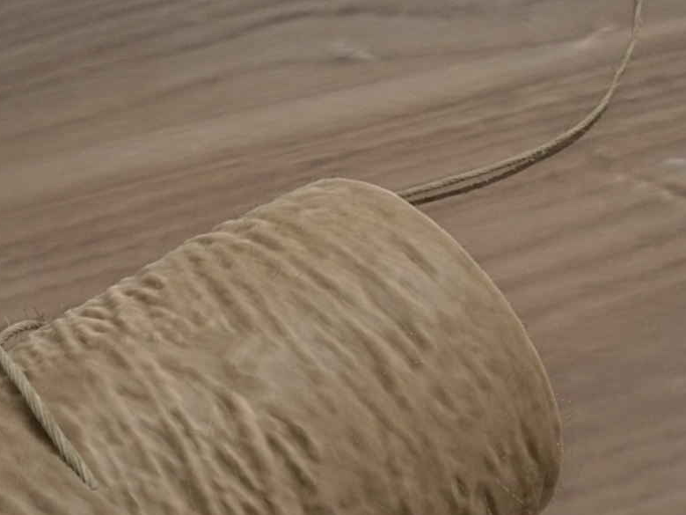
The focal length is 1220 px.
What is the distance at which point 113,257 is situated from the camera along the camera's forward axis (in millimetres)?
276

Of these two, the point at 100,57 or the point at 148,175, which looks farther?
the point at 100,57

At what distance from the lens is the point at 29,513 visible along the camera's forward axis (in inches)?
6.00

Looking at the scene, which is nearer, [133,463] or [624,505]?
[133,463]

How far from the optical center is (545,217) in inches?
10.93

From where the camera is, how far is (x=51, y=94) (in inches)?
12.34

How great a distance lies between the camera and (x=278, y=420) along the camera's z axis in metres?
0.164

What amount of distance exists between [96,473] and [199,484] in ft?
0.043

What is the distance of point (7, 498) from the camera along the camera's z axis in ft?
0.503

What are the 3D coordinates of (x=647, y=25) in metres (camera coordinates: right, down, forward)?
(0.080, -0.061, 0.320)

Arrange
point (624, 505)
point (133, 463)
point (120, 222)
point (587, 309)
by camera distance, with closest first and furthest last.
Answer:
point (133, 463)
point (624, 505)
point (587, 309)
point (120, 222)

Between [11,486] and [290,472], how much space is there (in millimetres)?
36

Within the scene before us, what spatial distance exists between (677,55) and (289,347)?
182 mm

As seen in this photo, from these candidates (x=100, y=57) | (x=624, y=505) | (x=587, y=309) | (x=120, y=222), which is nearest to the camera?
(x=624, y=505)

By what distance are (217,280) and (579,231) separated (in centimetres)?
12.1

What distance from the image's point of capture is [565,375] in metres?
0.249

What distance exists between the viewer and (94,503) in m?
0.154

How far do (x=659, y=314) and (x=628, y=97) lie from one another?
68 millimetres

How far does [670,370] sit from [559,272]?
0.109ft

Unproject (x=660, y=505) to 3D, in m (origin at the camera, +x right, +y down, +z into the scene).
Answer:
(0.060, 0.047, 0.228)

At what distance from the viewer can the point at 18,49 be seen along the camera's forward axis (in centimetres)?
32.6

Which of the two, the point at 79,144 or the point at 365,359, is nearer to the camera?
the point at 365,359

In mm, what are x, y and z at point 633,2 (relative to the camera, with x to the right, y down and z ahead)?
(78, -68, 327)
